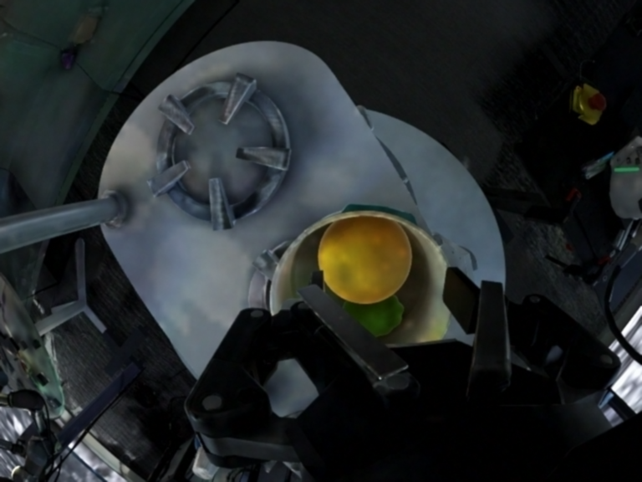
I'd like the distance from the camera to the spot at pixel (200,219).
It's about 0.267 meters away.

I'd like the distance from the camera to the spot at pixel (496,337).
It's about 0.078 meters away.

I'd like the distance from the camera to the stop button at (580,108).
It's about 0.459 meters away.

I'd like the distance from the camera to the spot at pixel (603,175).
It's about 0.474 meters away.

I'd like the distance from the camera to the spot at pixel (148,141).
It's about 0.266 meters away.

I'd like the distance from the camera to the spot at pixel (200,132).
It's about 0.261 meters away.

